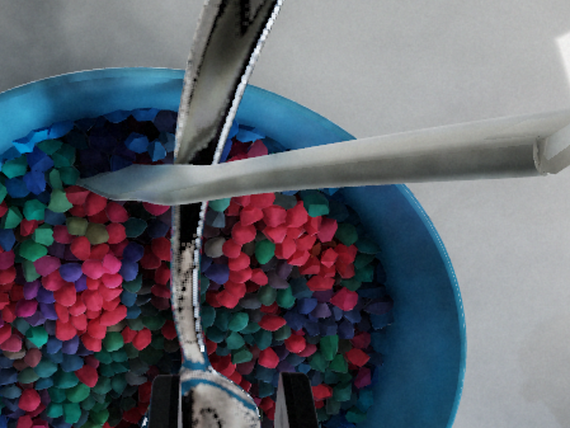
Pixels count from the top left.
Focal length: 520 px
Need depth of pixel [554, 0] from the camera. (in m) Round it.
0.19
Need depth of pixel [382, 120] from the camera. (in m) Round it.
0.19
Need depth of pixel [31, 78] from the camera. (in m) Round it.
0.17
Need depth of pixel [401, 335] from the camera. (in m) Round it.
0.17
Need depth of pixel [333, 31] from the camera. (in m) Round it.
0.18
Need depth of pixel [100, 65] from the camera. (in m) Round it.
0.17
